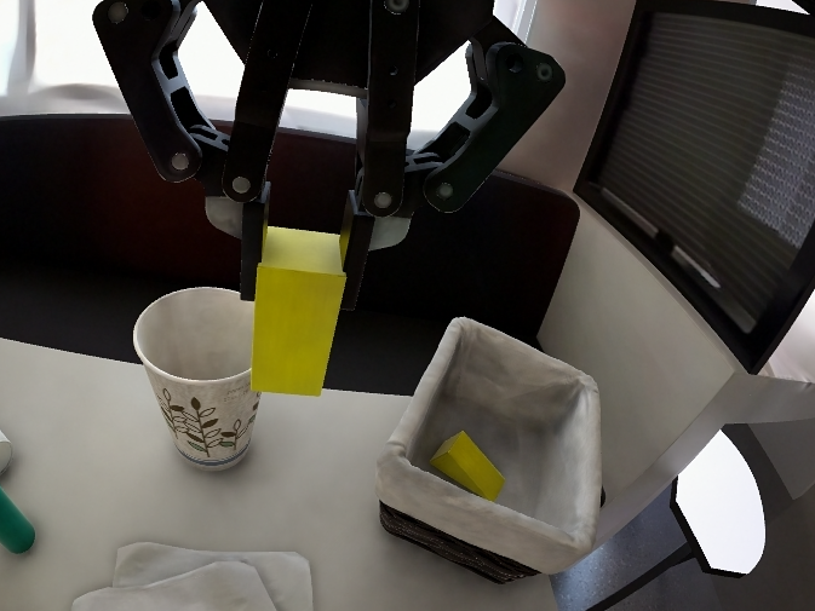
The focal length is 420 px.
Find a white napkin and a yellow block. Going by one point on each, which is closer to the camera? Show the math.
White napkin: pixel (156, 561), depth ~ 21.4 cm
Yellow block: pixel (305, 266), depth ~ 13.7 cm
Compare the depths: 13.7 < 21.4
Closer to the camera: yellow block
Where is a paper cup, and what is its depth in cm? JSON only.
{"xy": [190, 369], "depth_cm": 29.9}
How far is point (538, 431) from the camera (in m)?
0.358
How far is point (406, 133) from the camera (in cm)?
10.7
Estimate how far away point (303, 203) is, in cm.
80.7
